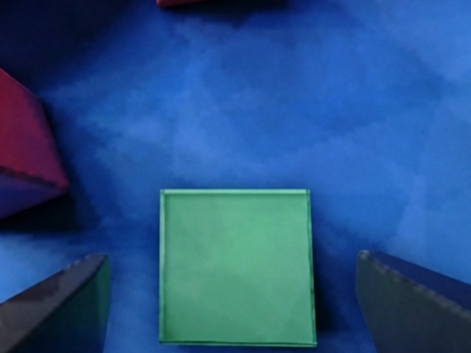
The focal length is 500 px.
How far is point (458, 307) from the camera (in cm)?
7.1
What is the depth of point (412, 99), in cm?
13.4
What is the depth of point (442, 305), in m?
0.07
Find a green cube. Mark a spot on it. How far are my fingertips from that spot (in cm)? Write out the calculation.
Where the fingertips would meet: pixel (232, 277), depth ≈ 10.8 cm
Green cube: pixel (254, 262), depth ≈ 10.4 cm
Ahead = object depth - fingertip depth = 10.4 - 10.8 = -0.4 cm
Right of the fingertips ≈ 0.4 cm
Down from the fingertips ≈ -0.4 cm
Total distance = √(ahead² + right² + down²) = √((-0.4)² + 0.4² + (-0.4)²) = 0.7 cm
